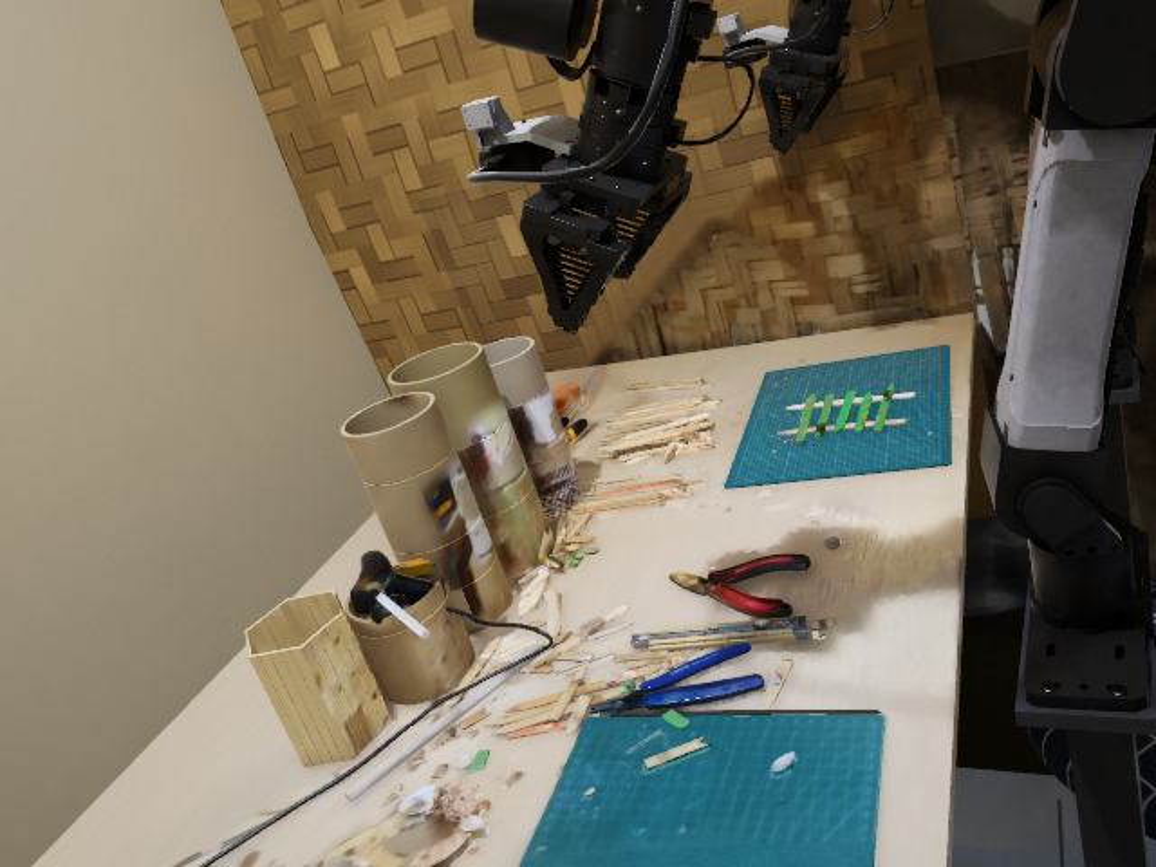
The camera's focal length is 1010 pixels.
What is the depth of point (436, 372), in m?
1.003
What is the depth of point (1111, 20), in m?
0.510
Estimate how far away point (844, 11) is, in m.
1.042
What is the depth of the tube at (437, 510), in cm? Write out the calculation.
True span ≈ 8.4 cm
Edges: (384, 532), (474, 496)
Apparent span = √((474 − 384)² + (532 − 496)²) = 97 px
Distance = focal length × true span ÷ apparent span = 1010 × 8.4 ÷ 97 = 87.5 cm
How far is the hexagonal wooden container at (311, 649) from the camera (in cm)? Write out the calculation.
True span ≈ 14.1 cm
Edges: (281, 601), (353, 760)
Apparent span = √((353 − 281)² + (760 − 601)²) = 175 px
Distance = focal length × true span ÷ apparent span = 1010 × 14.1 ÷ 175 = 81.4 cm
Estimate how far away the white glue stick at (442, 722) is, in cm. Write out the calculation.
True span ≈ 16.8 cm
Edges: (346, 798), (517, 664)
Apparent span = √((517 − 346)² + (798 − 664)²) = 217 px
Distance = focal length × true span ÷ apparent span = 1010 × 16.8 ÷ 217 = 78.2 cm
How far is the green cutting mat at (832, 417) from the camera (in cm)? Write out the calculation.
True span ≈ 22.0 cm
Edges: (746, 426), (951, 405)
Apparent span = √((951 − 746)² + (426 − 405)²) = 206 px
Distance = focal length × true span ÷ apparent span = 1010 × 22.0 ÷ 206 = 107.9 cm
